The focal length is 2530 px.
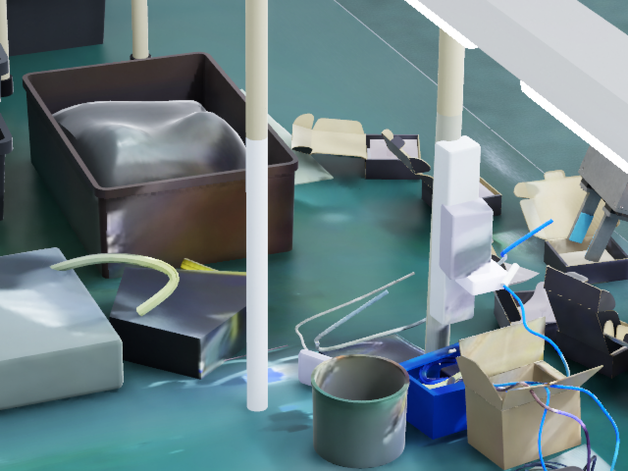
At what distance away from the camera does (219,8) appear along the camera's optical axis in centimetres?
477.5

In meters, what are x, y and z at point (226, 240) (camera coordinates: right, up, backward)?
(-0.132, -0.008, -3.810)

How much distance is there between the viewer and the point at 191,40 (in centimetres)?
462.7

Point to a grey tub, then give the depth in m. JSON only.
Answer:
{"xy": [359, 406], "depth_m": 3.247}

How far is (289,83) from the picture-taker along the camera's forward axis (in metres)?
4.45

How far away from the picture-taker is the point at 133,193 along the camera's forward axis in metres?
3.71

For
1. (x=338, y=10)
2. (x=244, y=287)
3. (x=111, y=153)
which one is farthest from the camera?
(x=338, y=10)

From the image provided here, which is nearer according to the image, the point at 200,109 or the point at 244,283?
the point at 244,283

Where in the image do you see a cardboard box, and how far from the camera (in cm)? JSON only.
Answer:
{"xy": [331, 143], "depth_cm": 411.9}

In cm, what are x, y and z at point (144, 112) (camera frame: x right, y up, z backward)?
(-27.0, 19.7, -404.5)

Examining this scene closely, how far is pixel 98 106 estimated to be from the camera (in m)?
4.07

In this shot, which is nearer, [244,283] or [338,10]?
[244,283]

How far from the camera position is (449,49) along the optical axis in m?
3.28

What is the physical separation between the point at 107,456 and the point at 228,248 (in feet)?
1.93

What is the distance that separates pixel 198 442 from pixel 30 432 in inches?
8.86

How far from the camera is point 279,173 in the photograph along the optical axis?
3.78 metres

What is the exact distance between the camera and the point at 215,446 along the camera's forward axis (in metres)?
3.34

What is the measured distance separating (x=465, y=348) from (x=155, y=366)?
1.562ft

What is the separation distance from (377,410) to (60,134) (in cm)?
86.5
